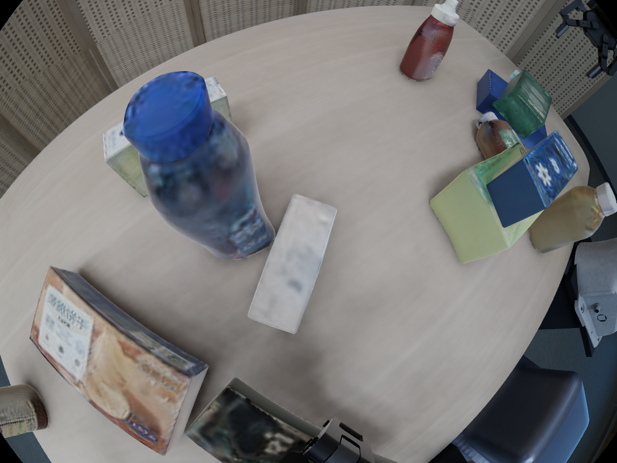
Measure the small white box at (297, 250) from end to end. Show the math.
Real size ≈ 10.0 cm
Edge pixels: (271, 326), (315, 200)
Size in the image = √((315 - 271)² + (326 - 200)²) = 133 px
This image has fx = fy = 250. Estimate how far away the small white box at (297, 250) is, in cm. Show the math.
Distance = focal length · real size / size in the image = 250 · 10.0 / 133 = 18.8 cm
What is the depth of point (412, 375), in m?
0.220
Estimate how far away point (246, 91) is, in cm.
30.3
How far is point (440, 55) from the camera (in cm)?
29.4
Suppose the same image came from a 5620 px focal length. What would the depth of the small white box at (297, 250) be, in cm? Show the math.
Distance = focal length · real size / size in the image = 5620 · 10.0 / 133 = 422.6 cm
